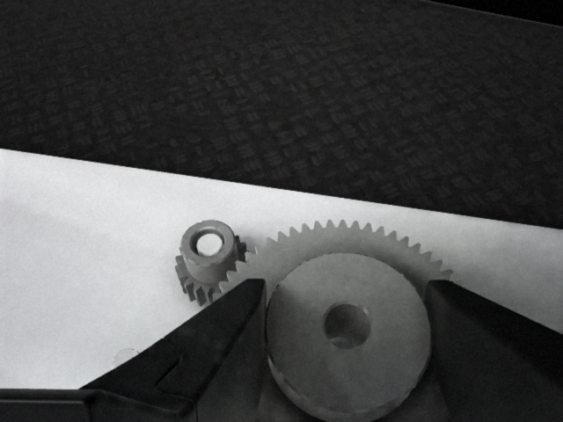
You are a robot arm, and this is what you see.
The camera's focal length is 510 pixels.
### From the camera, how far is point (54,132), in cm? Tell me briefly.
In camera coordinates, point (54,132) has a depth of 21.3 cm.

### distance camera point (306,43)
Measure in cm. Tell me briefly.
Measured from the camera, point (306,43) is 24.4 cm away.

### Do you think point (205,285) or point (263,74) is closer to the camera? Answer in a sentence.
Of point (205,285) and point (263,74), the lower depth value goes to point (205,285).

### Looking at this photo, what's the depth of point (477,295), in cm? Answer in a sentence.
From the look of it, point (477,295) is 9.4 cm from the camera.

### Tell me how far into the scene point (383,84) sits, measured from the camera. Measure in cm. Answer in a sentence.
From the look of it, point (383,84) is 22.5 cm from the camera.

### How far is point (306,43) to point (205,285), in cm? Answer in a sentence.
Measured in 3D, the distance from point (306,43) to point (205,285) is 14.2 cm.

